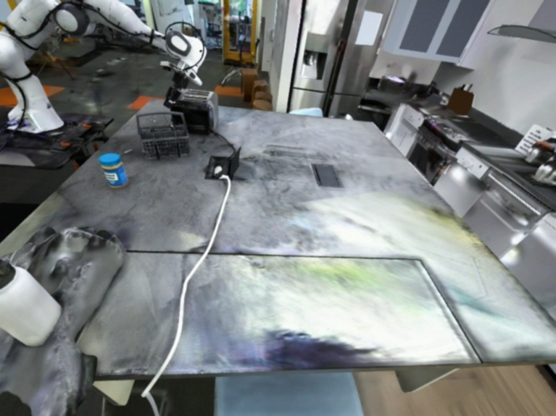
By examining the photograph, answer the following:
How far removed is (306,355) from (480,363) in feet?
1.612

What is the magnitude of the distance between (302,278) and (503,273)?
2.634 feet

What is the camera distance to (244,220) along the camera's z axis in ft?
3.225

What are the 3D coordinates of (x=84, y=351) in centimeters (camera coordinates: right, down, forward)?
(-46.8, 34.7, 58.4)

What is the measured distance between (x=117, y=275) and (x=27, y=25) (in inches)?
42.99

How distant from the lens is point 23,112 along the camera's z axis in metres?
1.143

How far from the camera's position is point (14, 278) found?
18.66 inches

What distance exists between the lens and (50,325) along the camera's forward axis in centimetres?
56.4

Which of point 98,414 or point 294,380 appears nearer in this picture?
point 294,380

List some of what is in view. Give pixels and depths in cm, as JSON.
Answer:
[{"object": "dark grey cutlery basket", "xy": [176, 137], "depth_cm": 118.9}, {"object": "white power cable", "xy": [177, 338], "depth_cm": 60.5}, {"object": "white water bottle", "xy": [28, 300], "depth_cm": 50.0}, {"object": "peanut butter jar", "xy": [114, 176], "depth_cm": 99.0}]

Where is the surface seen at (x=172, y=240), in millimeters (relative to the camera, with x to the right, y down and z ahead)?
(-374, 116, 861)

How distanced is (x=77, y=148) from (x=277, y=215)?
1076 millimetres

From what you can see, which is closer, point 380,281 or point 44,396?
point 44,396

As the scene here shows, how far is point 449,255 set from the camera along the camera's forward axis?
0.977 metres

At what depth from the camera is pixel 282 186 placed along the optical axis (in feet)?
3.922

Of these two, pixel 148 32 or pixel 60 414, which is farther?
pixel 148 32

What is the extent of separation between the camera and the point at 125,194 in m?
1.012

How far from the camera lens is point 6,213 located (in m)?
1.689
